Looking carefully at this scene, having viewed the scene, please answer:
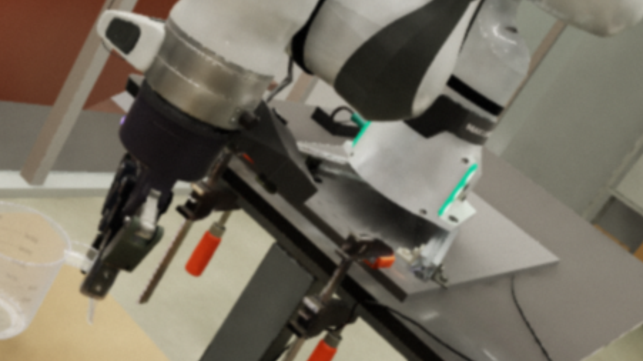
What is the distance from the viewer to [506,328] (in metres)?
1.061

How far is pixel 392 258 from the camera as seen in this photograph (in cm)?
97.6

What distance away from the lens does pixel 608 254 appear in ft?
5.872

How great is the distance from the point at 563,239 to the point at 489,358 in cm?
79.9

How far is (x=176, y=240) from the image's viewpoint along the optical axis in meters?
1.029

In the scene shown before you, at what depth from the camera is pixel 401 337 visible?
902 millimetres

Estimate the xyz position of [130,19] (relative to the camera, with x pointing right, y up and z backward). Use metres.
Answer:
(-0.139, 0.117, -0.623)

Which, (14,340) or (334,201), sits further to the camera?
(334,201)

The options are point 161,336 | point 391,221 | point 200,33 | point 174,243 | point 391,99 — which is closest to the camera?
point 200,33

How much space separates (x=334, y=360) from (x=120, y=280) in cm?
68.9

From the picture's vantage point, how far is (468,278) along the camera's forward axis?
43.43 inches

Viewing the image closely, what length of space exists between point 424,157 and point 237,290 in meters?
1.630

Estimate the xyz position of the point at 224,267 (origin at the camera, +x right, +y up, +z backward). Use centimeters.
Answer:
(-30.2, -27.1, -267.3)

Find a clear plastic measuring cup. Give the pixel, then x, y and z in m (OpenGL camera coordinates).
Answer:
[20, 270], at (-0.221, -0.066, -0.625)

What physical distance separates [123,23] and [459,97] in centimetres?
50.4

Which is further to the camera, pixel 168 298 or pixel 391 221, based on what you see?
pixel 168 298

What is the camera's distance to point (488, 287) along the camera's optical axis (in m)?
1.162

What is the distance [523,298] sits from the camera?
3.957 ft
